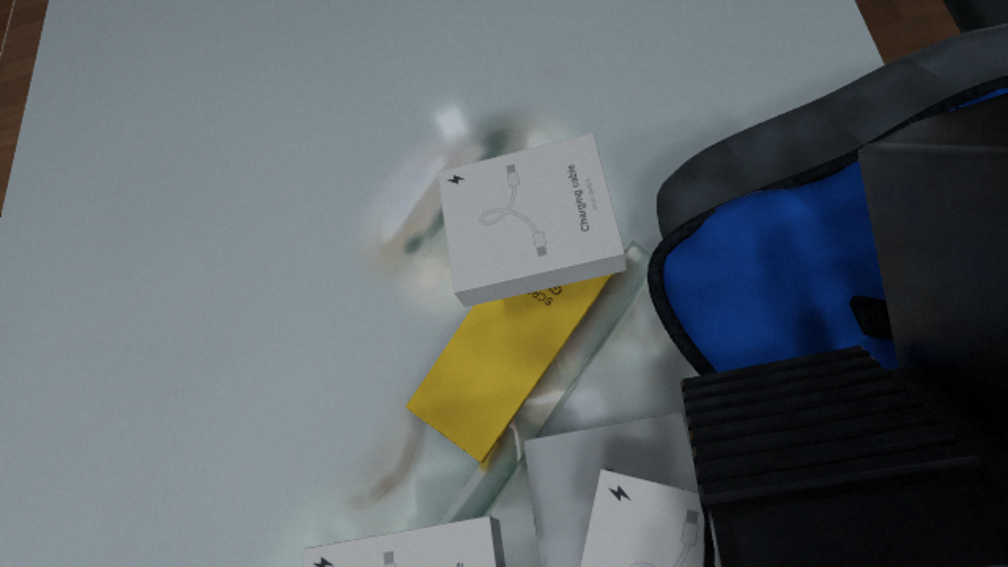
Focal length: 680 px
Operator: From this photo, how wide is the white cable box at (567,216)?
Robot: 0.079 m.
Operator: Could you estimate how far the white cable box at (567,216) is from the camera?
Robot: 0.317 m.
